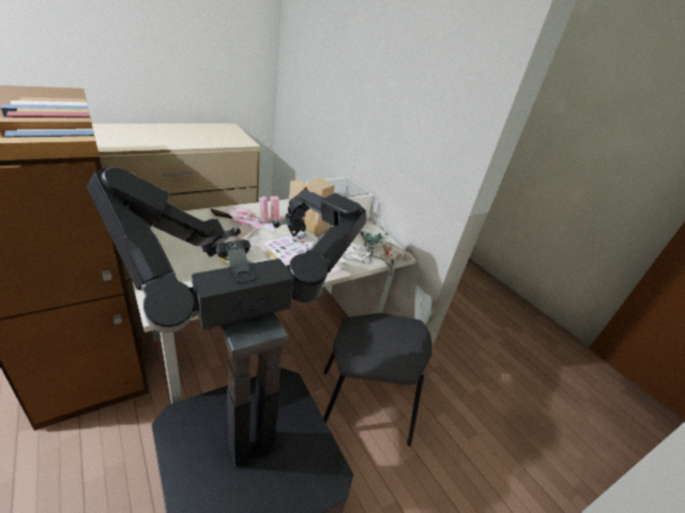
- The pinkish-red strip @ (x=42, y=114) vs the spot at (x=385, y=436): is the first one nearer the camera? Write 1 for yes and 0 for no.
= 1
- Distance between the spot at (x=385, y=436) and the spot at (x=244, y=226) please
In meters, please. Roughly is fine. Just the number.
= 1.2
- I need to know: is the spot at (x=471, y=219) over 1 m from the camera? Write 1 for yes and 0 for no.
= 1
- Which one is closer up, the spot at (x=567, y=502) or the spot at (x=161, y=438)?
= spot at (x=161, y=438)
